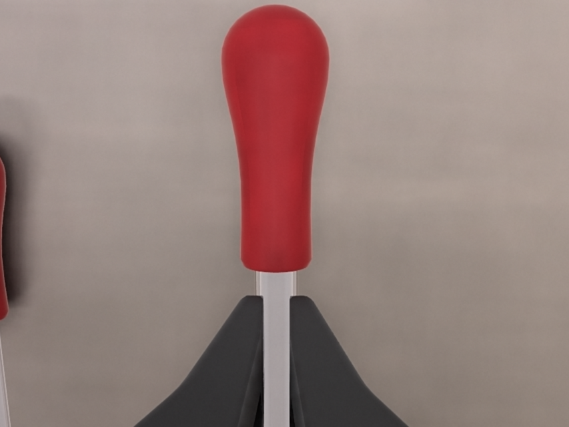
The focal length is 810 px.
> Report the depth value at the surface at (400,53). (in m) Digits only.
0.168
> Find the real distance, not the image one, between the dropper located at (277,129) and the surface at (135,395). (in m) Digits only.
0.091
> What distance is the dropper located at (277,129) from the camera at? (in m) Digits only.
0.111
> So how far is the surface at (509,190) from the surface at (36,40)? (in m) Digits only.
0.104
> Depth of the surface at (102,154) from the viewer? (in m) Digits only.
0.171
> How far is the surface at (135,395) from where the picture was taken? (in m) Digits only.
0.179
